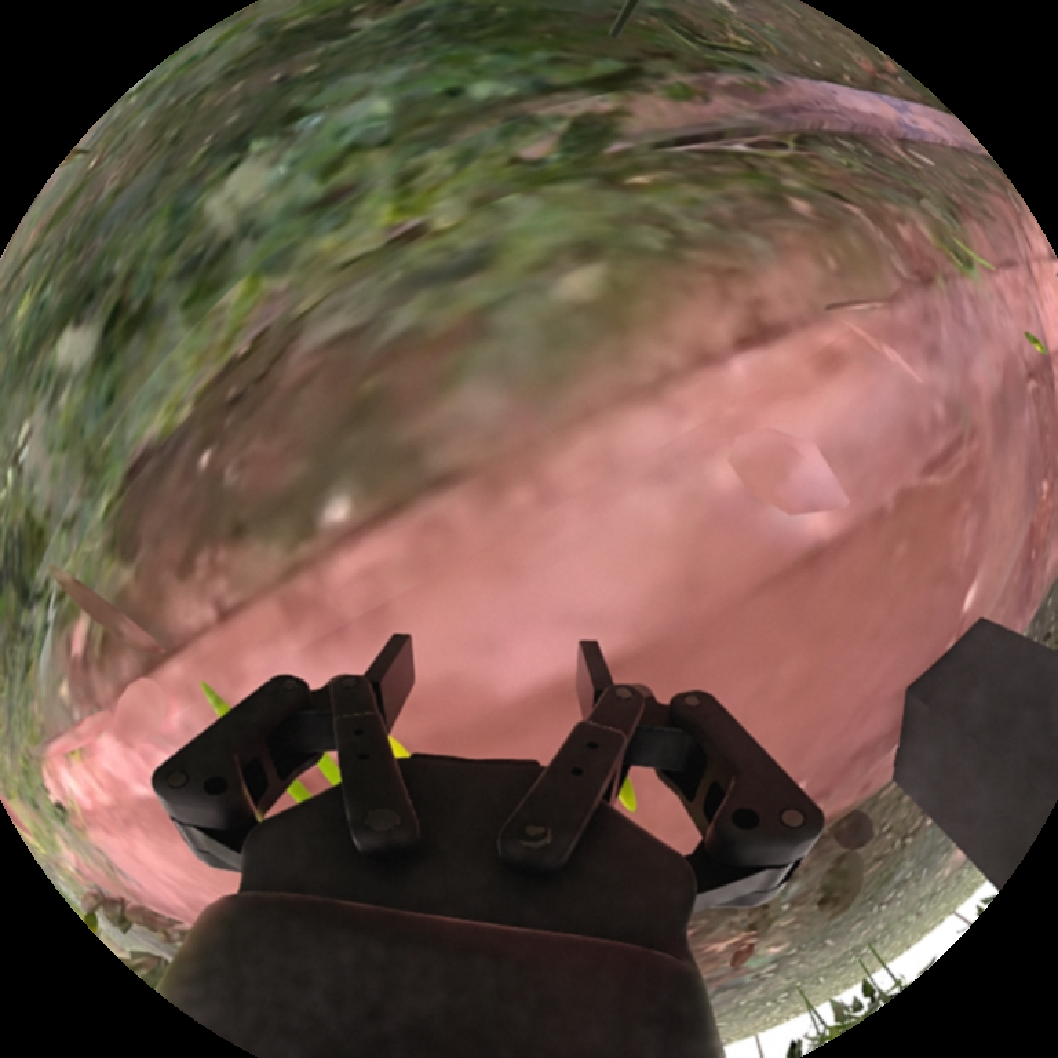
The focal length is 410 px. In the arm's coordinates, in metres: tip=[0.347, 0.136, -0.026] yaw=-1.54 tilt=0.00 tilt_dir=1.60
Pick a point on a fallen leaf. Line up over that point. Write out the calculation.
Fallen leaf: at (779, 464)
Going straight down, the gripper lands at: (503, 608)
Error right in the image: about 0.149 m
Error up in the image: about 0.080 m
Image right, in the arm's axes = (cos(yaw), sin(yaw)) = (cos(-1.54), sin(-1.54)) = (0.031, -1.000)
Image up, in the arm's axes = (-sin(yaw), cos(yaw)) = (1.000, 0.031)
Move = error right * image right + error up * image up = 0.149 * (0.031, -1.000) + 0.080 * (1.000, 0.031) = (0.085, -0.147) m
Goal = tip + move = (0.347, 0.136) + (0.085, -0.147) = (0.432, -0.011) m
Length of the move = sqrt(0.085^2 + (-0.147)^2) = 0.170 m
Lined up before the move (within 0.02 m)? 0.170 >= 0.02, so no
